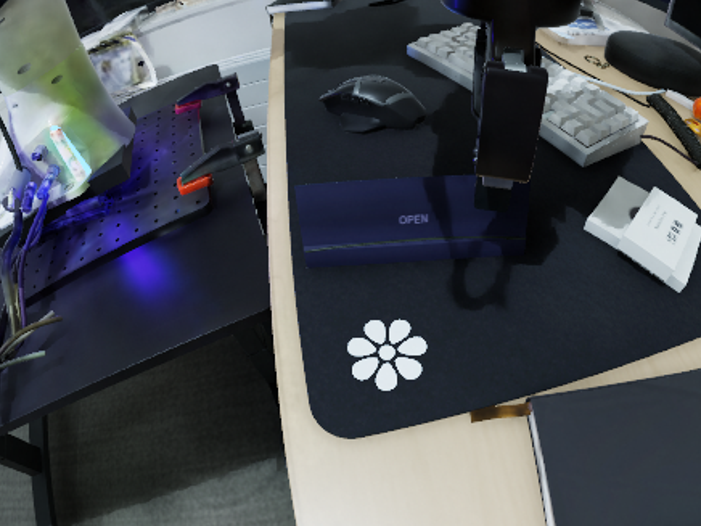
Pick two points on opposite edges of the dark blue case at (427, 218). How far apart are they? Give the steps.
True size ≈ 16.4 cm
Edges: (300, 226), (527, 212)
Apparent size = √((527 − 300)² + (226 − 212)²) = 227 px
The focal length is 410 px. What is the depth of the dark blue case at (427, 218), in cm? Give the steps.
Depth = focal length × true size / apparent size = 410 × 16.4 / 227 = 29.6 cm
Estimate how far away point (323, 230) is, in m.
0.285
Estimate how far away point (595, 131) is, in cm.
34.9
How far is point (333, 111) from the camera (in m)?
0.414
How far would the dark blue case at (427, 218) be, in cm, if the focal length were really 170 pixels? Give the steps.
Depth = focal length × true size / apparent size = 170 × 16.4 / 227 = 12.3 cm
